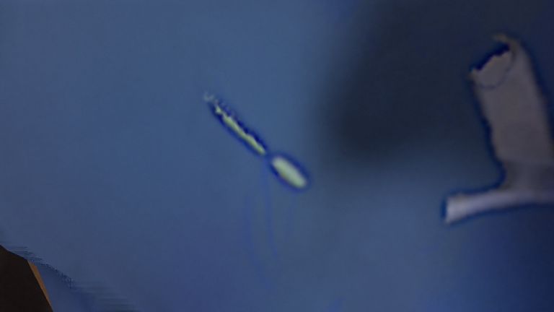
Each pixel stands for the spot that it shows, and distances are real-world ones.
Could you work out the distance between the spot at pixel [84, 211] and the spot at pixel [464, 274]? 14.4 centimetres
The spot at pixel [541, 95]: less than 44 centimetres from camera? yes
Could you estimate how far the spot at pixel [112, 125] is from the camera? 20.1 centimetres
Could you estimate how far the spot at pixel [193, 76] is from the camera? 19.8 centimetres
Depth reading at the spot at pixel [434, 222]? 21.2 centimetres
